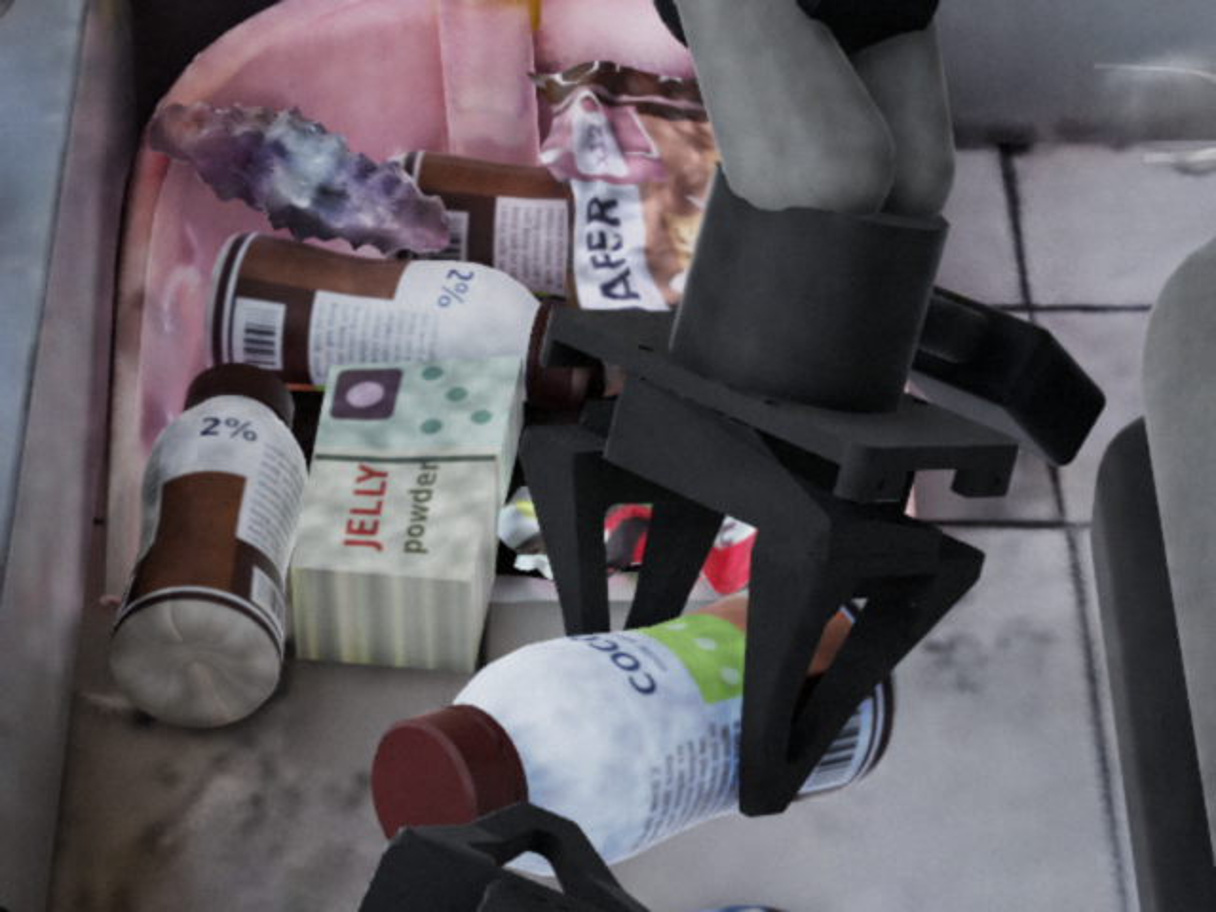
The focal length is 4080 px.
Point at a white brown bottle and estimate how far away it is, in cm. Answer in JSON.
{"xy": [209, 468], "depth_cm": 133.9}
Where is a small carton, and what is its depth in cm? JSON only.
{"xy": [379, 441], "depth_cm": 136.6}
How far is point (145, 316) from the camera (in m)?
1.413
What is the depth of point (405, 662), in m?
1.345
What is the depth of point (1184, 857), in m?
1.129
